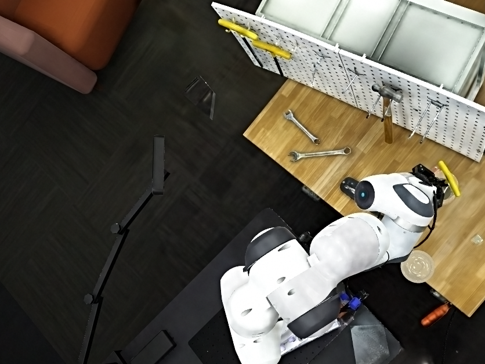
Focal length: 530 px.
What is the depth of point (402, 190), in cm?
122.9
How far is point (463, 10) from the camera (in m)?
1.281
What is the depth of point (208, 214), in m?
2.633
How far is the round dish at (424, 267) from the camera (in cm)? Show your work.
Real size ≈ 9.5 cm
Edges: (407, 279), (429, 255)
Size in pixels = √((429 − 407)² + (279 − 255)²) = 33 px
Depth = focal length × real size / size in pixels = 530 × 9.5 / 33 = 152.6 cm
